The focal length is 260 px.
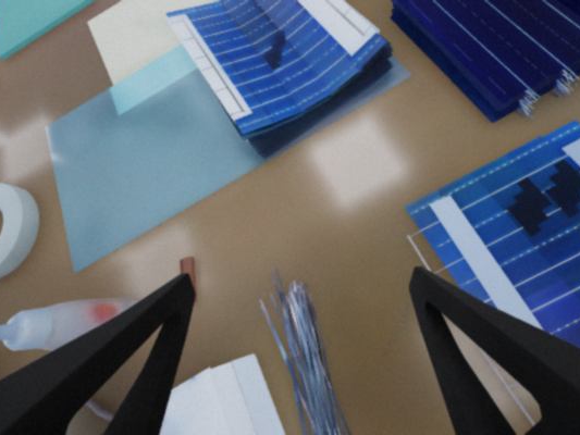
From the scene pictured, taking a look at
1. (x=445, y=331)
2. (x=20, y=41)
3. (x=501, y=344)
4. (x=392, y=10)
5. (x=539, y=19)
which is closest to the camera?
(x=501, y=344)

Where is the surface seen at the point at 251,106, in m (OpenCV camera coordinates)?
(-0.038, -0.116, 0.268)

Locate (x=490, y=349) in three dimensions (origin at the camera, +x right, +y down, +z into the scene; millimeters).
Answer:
(55, 36, 67)

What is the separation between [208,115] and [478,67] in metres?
0.292

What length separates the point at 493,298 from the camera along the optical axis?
19.4 centimetres

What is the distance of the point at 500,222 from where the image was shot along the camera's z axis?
0.682ft

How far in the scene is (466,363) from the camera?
0.088 meters

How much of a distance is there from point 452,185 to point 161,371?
0.250 meters

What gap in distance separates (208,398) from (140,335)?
18.9 centimetres

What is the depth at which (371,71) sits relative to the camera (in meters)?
0.265

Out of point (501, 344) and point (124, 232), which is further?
point (124, 232)

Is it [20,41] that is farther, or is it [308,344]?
[20,41]

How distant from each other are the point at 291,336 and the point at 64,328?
0.171 meters

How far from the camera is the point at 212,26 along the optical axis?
0.323 metres

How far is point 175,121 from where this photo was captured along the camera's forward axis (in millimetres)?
331

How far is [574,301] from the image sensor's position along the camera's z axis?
18.1 cm

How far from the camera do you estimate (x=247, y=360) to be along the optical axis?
0.225 metres
